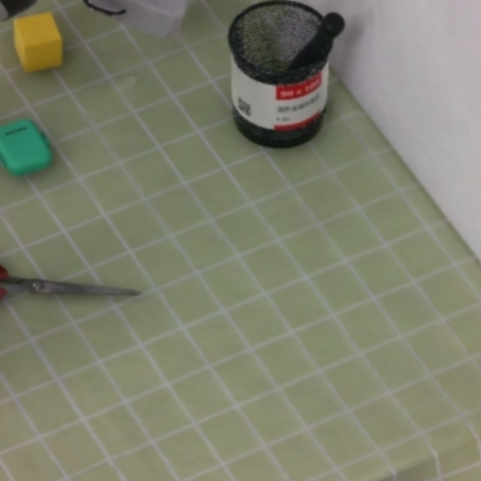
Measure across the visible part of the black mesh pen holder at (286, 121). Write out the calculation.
Actual size: about 12.7 cm
Edges: (280, 0), (280, 147)
Apparent size = 147 - 0 = 147 px
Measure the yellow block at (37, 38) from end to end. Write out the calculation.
Actual size: about 4.8 cm
Edges: (32, 15), (44, 69)
Apparent size = sqrt((44 - 32)^2 + (69 - 15)^2) = 55 px
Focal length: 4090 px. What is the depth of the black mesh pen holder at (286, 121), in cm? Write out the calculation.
Depth = focal length * actual size / apparent size = 4090 * 12.7 / 147 = 353.4 cm
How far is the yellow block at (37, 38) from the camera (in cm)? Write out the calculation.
Depth = focal length * actual size / apparent size = 4090 * 4.8 / 55 = 356.9 cm
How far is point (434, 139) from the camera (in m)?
3.441
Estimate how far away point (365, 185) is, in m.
3.502
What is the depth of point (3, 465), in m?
3.298
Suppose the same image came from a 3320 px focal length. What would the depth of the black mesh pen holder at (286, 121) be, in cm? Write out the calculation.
Depth = focal length * actual size / apparent size = 3320 * 12.7 / 147 = 286.8 cm
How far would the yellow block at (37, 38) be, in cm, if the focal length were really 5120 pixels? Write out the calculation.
Depth = focal length * actual size / apparent size = 5120 * 4.8 / 55 = 446.8 cm
